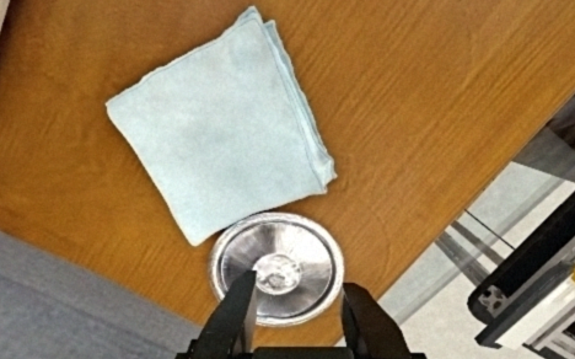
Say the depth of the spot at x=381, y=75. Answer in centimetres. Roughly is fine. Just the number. 16
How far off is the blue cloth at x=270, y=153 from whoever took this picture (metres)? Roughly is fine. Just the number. 0.17
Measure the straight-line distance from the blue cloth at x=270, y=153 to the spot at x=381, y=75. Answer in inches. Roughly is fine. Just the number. 3
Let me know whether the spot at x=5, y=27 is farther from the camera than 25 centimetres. No.
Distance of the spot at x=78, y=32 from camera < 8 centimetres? No.
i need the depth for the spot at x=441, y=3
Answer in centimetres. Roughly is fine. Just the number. 15
